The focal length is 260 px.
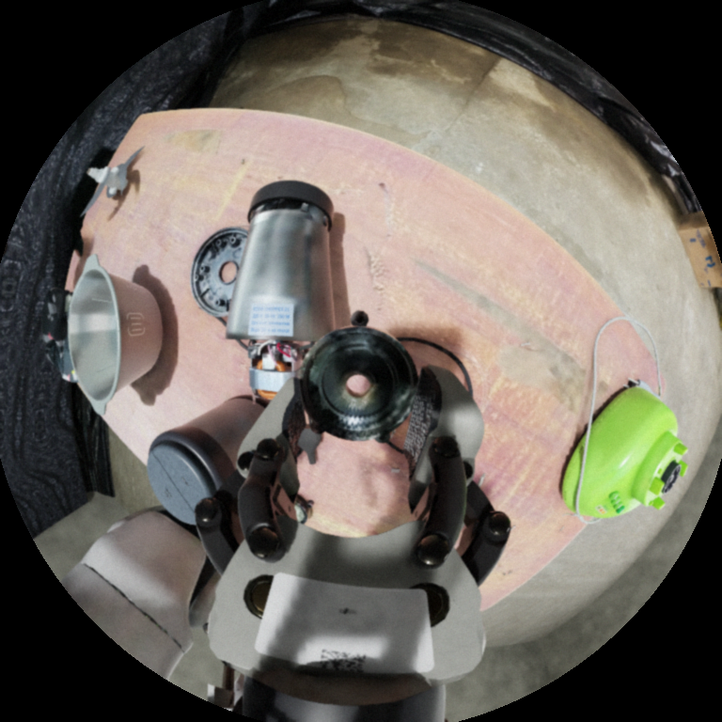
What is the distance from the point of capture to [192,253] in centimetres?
26.3

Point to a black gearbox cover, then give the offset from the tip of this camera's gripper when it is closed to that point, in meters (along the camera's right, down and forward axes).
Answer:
(344, 346), offset (-0.007, -0.018, -0.007)

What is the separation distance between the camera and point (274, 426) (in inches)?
3.74

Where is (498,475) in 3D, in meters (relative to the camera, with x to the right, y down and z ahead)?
(0.178, 0.147, 0.277)

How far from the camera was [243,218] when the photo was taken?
9.92 inches

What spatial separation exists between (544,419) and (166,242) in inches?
22.03

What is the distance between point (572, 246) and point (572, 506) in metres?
1.14

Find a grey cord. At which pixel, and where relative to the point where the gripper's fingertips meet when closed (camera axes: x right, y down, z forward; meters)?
(605,324), offset (0.324, -0.059, 0.098)

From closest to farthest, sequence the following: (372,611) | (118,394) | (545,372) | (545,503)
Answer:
(372,611) → (545,372) → (545,503) → (118,394)

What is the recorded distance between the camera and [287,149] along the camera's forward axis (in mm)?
233

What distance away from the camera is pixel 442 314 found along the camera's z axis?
253 millimetres

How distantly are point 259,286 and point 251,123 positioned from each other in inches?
11.56

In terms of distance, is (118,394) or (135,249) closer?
(135,249)

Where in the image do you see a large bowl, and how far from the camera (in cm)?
(126, 321), 20.1 cm

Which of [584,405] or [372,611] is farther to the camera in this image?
[584,405]

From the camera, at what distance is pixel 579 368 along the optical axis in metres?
0.25

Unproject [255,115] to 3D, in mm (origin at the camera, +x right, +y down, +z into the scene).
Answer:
(-150, -349, 224)

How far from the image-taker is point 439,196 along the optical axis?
23.1cm

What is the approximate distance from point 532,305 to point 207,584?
25.40 inches

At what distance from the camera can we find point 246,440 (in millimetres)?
90
